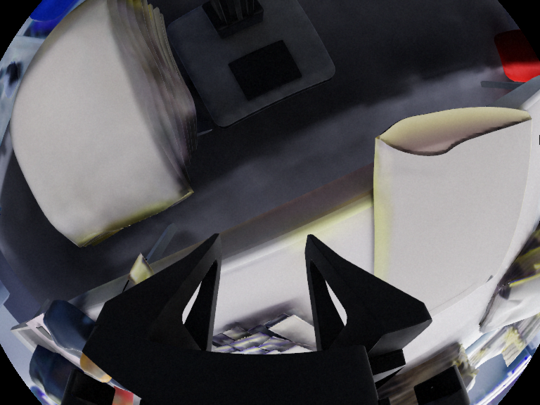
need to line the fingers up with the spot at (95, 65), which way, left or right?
left

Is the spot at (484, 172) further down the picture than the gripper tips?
no

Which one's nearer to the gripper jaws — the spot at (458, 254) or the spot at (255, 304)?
spot at (255, 304)

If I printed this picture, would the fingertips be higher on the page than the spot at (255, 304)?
yes

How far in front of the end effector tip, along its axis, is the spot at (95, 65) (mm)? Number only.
174

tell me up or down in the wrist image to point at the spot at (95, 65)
up

